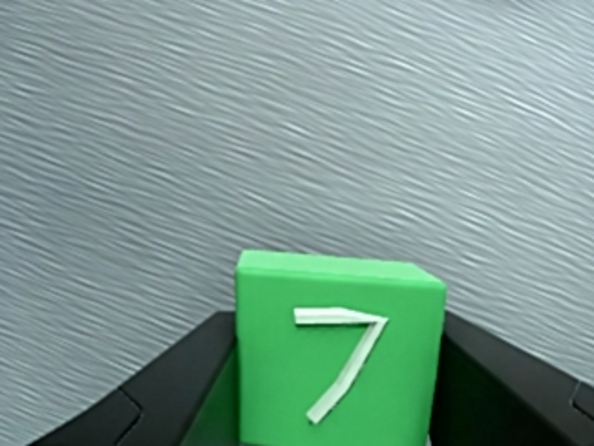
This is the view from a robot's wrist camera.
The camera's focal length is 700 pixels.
(1) Which one is farther, camera-wise: point (392, 313) or point (556, 59)?
A. point (556, 59)
B. point (392, 313)
Solution: A
(2) Distance of point (499, 311) from the lens?
A. 14.4 cm
B. 23.1 cm
C. 37.1 cm
D. 59.7 cm
Solution: A
(3) Give me the range from the camera to the small green cube at pixel (324, 318).
A. 9.5 cm
B. 5.1 cm
Solution: A
(4) Give the depth of point (276, 331) relative to the camera.
A. 6.7 cm
B. 13.7 cm
C. 9.5 cm
Solution: C
(5) Under 30 cm from the camera, point (362, 112)?
A. No
B. Yes
Solution: B
(6) What's the z-distance of point (540, 337) from the camera?
A. 7.6 cm
B. 14.5 cm
Solution: B
